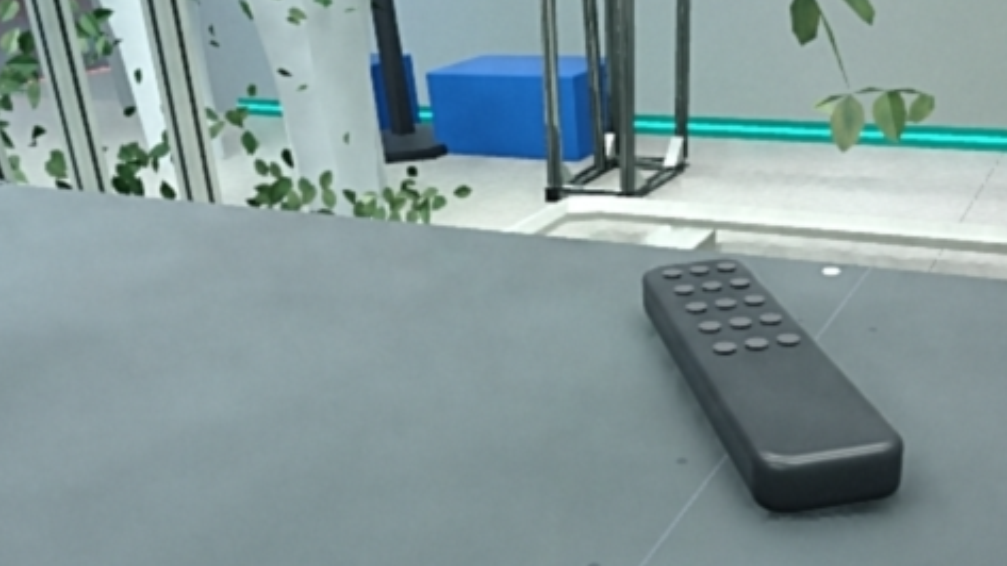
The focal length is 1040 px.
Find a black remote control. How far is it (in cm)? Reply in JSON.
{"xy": [758, 384], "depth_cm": 26.5}
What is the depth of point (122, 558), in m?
0.239
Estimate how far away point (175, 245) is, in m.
0.453
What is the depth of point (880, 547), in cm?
22.6
